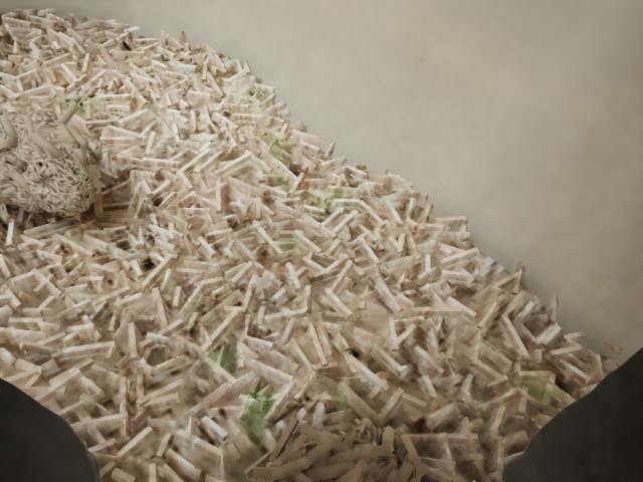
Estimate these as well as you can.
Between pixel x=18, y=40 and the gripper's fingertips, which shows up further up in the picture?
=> In the picture, pixel x=18, y=40 appears further up.
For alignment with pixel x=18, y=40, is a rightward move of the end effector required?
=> No.
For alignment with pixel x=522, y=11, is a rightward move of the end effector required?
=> Yes.
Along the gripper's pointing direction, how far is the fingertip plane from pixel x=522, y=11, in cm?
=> 4.1 cm from the fingertips.
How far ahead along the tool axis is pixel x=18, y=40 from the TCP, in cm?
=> Close to 10.0 cm.
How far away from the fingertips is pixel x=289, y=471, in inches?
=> My estimate: 0.5 in.
